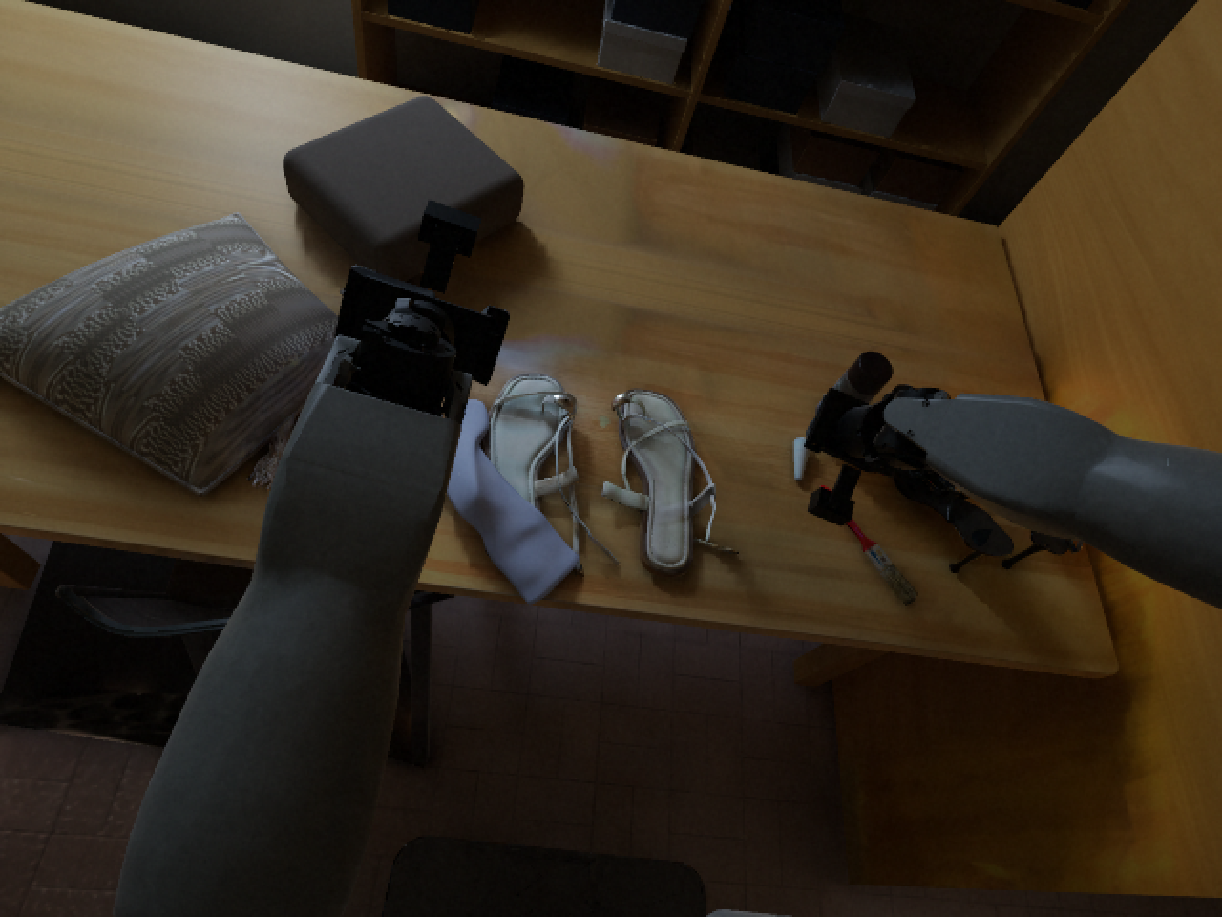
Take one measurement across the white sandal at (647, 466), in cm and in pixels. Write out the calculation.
Physical size ≈ 22.8 cm
Opposite edges: (616, 395), (691, 564)
Size in the image = √((691 − 616)² + (564 − 395)²) = 185 px
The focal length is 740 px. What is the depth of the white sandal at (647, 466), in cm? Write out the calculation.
Distance from the camera = focal length × physical size ÷ size in the image = 740 × 22.8 ÷ 185 = 91.2 cm
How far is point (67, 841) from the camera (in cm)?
124.7
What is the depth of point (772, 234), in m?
1.183
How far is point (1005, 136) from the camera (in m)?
1.876
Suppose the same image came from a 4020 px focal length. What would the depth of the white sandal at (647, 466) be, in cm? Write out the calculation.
Distance from the camera = focal length × physical size ÷ size in the image = 4020 × 22.8 ÷ 185 = 495.4 cm
